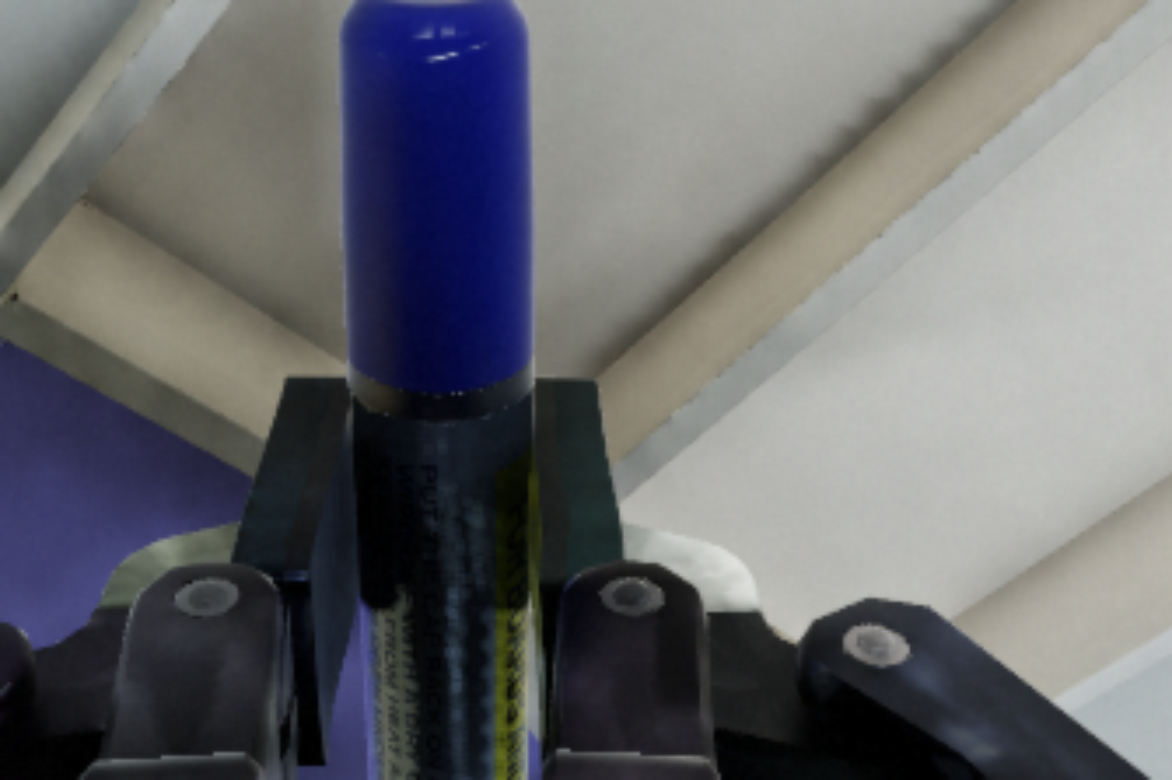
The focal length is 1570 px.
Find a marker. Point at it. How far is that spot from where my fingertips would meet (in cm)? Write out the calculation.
Where the fingertips would meet: pixel (446, 459), depth ≈ 17.1 cm
Marker: pixel (421, 750), depth ≈ 16.6 cm
Ahead = object depth - fingertip depth = 16.6 - 17.1 = -0.5 cm
Right of the fingertips ≈ -0.2 cm
Down from the fingertips ≈ 3.0 cm
Straight-line distance = √(ahead² + right² + down²) = √((-0.5)² + (-0.2)² + 3.0²) = 3.0 cm
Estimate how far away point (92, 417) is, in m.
0.25
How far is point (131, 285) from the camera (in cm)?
21.8
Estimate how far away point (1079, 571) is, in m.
0.26
